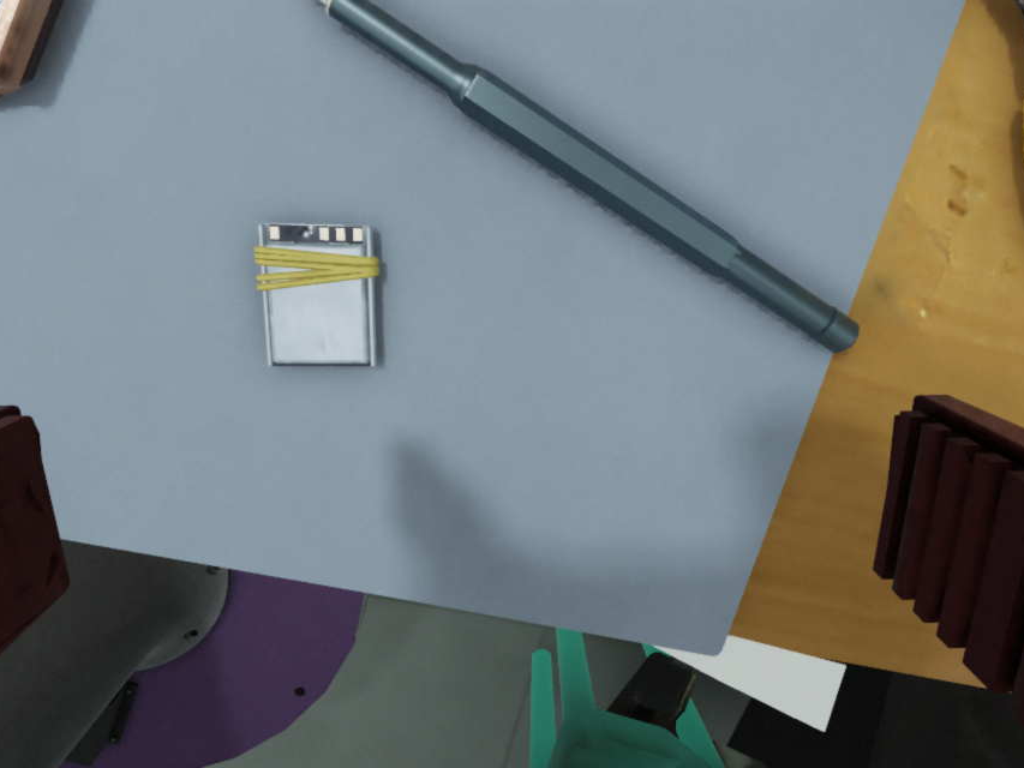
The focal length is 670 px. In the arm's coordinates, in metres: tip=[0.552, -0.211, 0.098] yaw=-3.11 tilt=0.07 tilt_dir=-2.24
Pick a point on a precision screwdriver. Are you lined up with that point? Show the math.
Precision screwdriver: at (604, 179)
Where the gripper would land: (473, 353)
Error right in the picture: about 0.028 m
Error up in the picture: about 0.038 m
Picture right, in the arm's axes = (cos(yaw), sin(yaw)) = (cos(-3.11), sin(-3.11)) = (-1.000, -0.032)
Picture up, in the arm's axes = (-sin(yaw), cos(yaw)) = (0.032, -1.000)
Move = error right * picture right + error up * picture up = 0.028 * (-1.000, -0.032) + 0.038 * (0.032, -1.000) = (-0.027, -0.039) m
Target = tip + move = (0.552, -0.211) + (-0.027, -0.039) = (0.525, -0.250) m
Length of the move = sqrt((-0.027)^2 + (-0.039)^2) = 0.047 m
Lined up (within 0.02 m)? 0.047 >= 0.02, so no
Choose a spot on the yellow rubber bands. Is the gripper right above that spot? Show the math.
Yellow rubber bands: at (337, 269)
Where the gripper would land: (473, 353)
Error right in the picture: about -0.028 m
Error up in the picture: about 0.020 m
Picture right, in the arm's axes = (cos(yaw), sin(yaw)) = (cos(-3.11), sin(-3.11)) = (-1.000, -0.032)
Picture up, in the arm's axes = (-sin(yaw), cos(yaw)) = (0.032, -1.000)
Move = error right * picture right + error up * picture up = -0.028 * (-1.000, -0.032) + 0.020 * (0.032, -1.000) = (0.029, -0.019) m
Target = tip + move = (0.552, -0.211) + (0.029, -0.019) = (0.581, -0.230) m
Length of the move = sqrt(0.029^2 + (-0.019)^2) = 0.035 m
Lined up (within 0.02 m)? 0.035 >= 0.02, so no
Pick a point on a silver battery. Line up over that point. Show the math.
Silver battery: at (333, 335)
Where the gripper would land: (473, 353)
Error right in the picture: about -0.031 m
Error up in the picture: about 0.005 m
Picture right, in the arm's axes = (cos(yaw), sin(yaw)) = (cos(-3.11), sin(-3.11)) = (-1.000, -0.032)
Picture up, in the arm's axes = (-sin(yaw), cos(yaw)) = (0.032, -1.000)
Move = error right * picture right + error up * picture up = -0.031 * (-1.000, -0.032) + 0.005 * (0.032, -1.000) = (0.031, -0.004) m
Target = tip + move = (0.552, -0.211) + (0.031, -0.004) = (0.583, -0.215) m
Length of the move = sqrt(0.031^2 + (-0.004)^2) = 0.031 m
Lined up before the move (within 0.02 m)? 0.031 >= 0.02, so no
